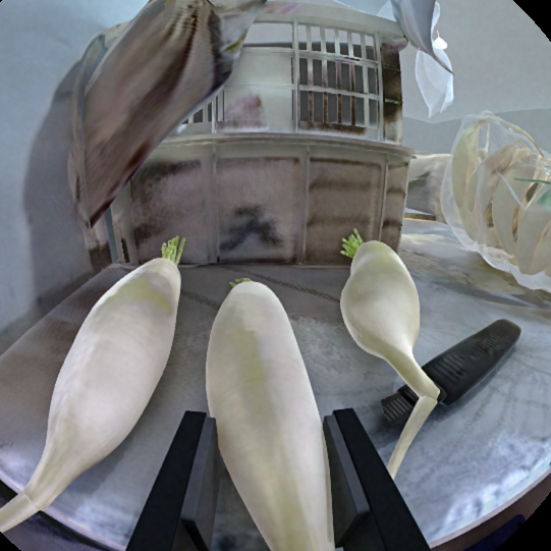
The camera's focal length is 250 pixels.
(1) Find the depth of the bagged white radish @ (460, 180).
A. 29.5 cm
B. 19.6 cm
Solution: A
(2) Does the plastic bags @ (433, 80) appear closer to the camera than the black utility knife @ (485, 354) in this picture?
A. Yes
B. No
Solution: B
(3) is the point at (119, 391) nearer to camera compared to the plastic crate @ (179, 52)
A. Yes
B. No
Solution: A
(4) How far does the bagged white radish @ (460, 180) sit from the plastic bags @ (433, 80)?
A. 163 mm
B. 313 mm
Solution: A
